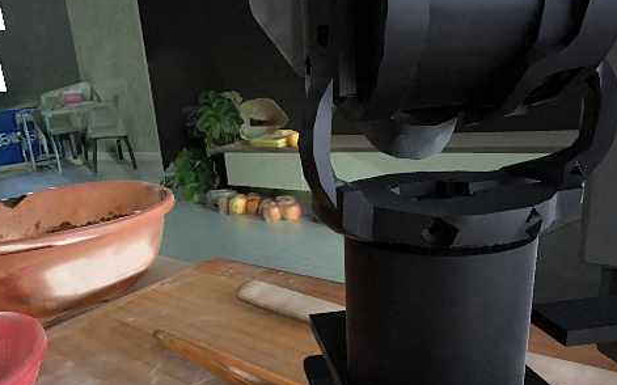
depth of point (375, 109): 13 centimeters.
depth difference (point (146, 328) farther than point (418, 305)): 32 centimeters.
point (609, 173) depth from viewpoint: 55 centimeters.
